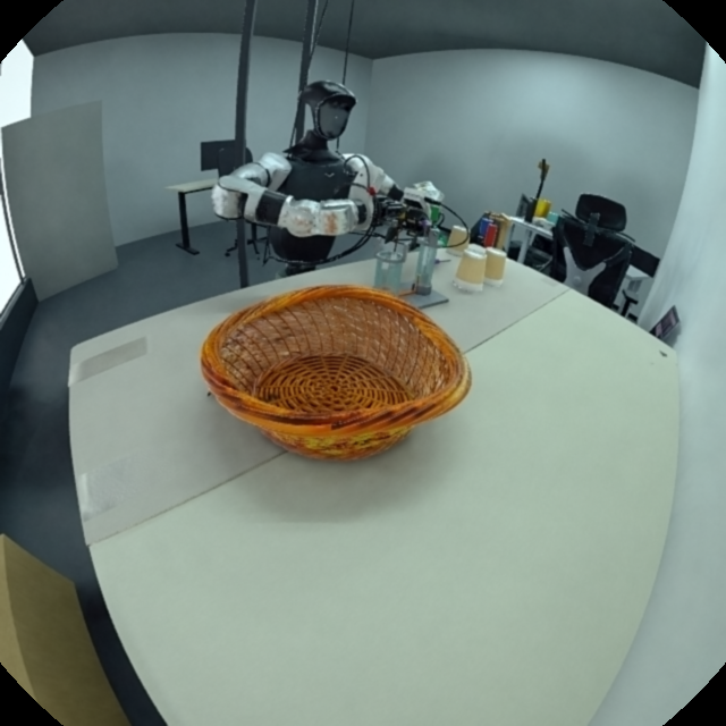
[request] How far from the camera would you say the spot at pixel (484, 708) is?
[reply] 12.7cm
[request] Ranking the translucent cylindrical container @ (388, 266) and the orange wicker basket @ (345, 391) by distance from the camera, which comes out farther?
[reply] The translucent cylindrical container
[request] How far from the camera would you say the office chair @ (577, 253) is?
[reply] 145.1cm
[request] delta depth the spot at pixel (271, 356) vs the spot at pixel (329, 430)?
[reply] 17.1cm
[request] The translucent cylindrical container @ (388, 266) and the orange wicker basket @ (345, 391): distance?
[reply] 26.5cm
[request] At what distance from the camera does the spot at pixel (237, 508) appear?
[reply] 25.7cm
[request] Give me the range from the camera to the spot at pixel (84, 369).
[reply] 37.1cm
